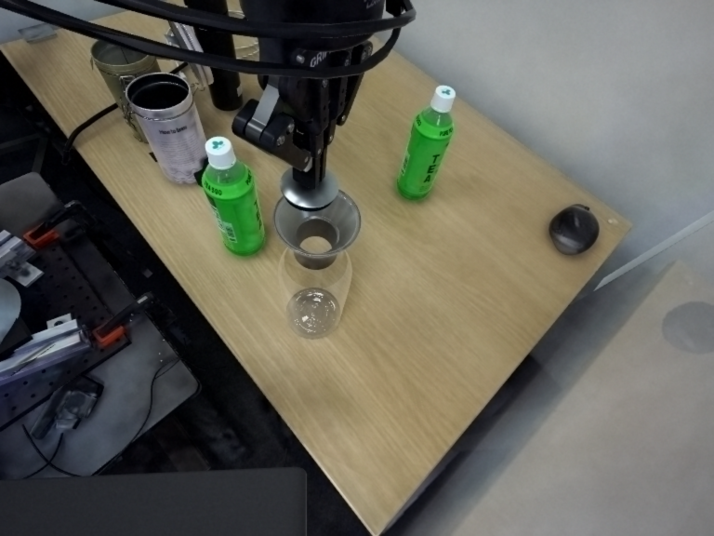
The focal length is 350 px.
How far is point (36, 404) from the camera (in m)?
0.525
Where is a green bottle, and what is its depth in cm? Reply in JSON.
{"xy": [440, 133], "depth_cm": 55.1}
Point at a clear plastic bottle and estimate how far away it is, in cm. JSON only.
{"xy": [323, 298], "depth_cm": 39.6}
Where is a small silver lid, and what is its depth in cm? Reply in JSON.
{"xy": [321, 201], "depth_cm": 29.8}
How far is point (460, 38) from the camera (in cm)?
86.2
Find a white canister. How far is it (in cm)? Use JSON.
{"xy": [149, 102], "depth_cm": 56.9}
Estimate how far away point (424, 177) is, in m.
0.626
